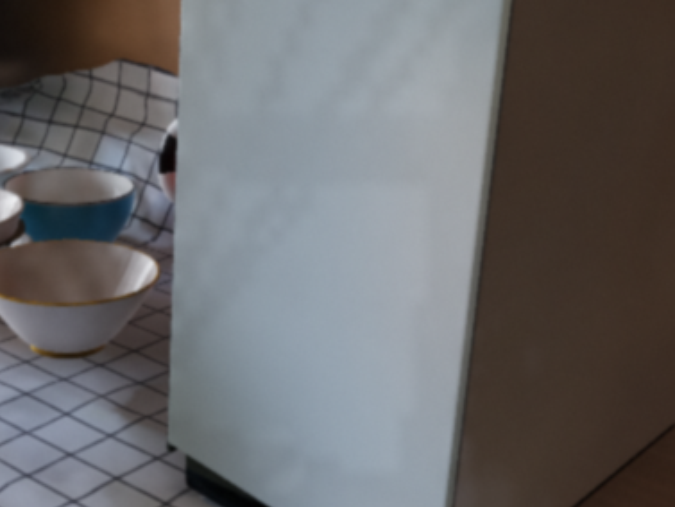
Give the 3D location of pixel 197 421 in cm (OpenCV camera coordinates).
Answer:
(-8.8, 10.6, 73.1)

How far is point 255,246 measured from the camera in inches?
26.16

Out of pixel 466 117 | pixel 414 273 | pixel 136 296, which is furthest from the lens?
pixel 136 296

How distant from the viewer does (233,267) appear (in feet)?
2.231

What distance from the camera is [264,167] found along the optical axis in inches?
25.47

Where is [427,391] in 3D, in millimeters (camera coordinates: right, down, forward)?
(46, 71, 601)

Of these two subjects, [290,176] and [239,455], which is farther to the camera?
[239,455]

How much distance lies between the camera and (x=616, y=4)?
24.40 inches

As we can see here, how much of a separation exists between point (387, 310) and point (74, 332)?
38.9cm

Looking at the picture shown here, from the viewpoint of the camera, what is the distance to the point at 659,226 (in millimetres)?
753

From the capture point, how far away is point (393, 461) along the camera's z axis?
62.6 centimetres

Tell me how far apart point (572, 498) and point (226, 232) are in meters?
0.280

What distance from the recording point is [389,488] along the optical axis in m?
0.632

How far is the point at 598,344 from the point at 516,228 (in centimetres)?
16.1

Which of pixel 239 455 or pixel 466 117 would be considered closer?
pixel 466 117

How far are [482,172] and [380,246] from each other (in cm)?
7.6

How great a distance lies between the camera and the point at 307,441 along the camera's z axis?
66.8 centimetres
